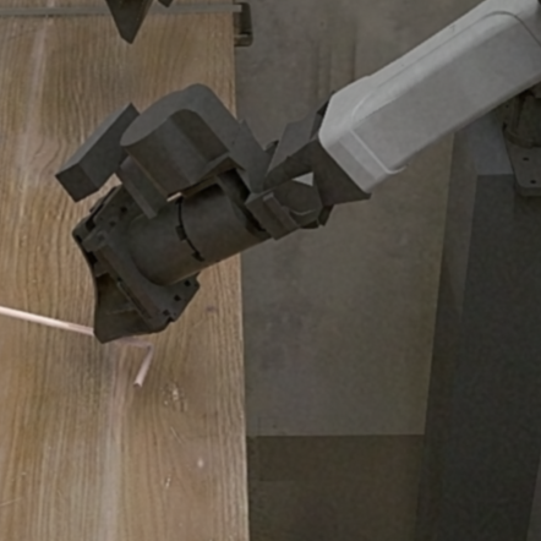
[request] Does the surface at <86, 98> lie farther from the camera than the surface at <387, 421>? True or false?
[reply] false
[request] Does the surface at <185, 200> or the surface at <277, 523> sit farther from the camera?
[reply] the surface at <277, 523>
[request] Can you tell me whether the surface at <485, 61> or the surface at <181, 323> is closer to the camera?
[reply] the surface at <485, 61>
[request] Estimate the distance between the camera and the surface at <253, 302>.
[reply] 235 centimeters
